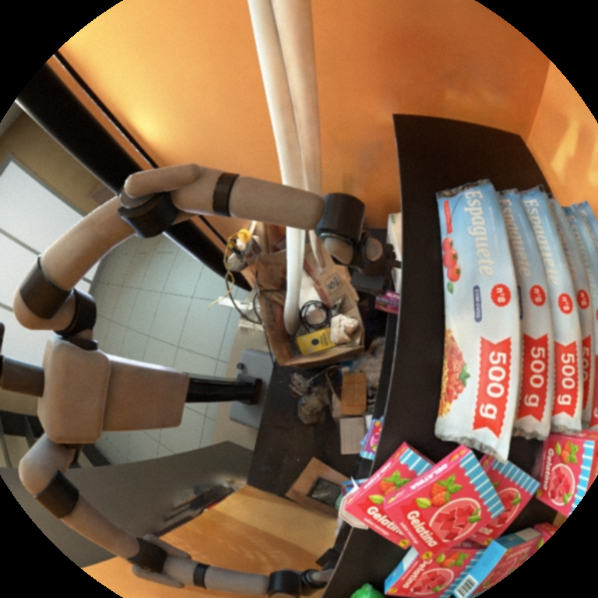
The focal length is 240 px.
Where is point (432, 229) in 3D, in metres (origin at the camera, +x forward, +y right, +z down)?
(0.261, 0.169, -0.088)

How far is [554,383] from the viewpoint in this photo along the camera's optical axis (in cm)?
12.6

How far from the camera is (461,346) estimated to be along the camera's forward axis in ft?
0.625

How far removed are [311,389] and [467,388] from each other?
84.3cm

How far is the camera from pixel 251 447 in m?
1.376

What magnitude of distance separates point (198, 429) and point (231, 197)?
180.4cm

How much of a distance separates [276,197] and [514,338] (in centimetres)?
30.2

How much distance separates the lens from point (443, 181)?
28.0cm

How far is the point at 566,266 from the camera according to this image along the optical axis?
0.140 metres

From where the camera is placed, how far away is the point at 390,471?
0.167 metres

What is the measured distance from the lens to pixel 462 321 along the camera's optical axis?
0.648 feet

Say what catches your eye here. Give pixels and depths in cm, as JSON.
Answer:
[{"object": "orange-brown box", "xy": [353, 392], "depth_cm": 82.6}, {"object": "pink box", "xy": [459, 482], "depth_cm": 12.5}]

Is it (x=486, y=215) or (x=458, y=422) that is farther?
(x=486, y=215)

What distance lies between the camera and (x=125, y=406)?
15.52 inches

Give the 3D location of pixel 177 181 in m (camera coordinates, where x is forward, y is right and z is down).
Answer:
(0.255, -0.156, -0.151)

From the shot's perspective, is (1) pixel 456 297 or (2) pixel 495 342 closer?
(2) pixel 495 342

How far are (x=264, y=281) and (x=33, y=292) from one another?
713 mm

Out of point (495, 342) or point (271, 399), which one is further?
point (271, 399)
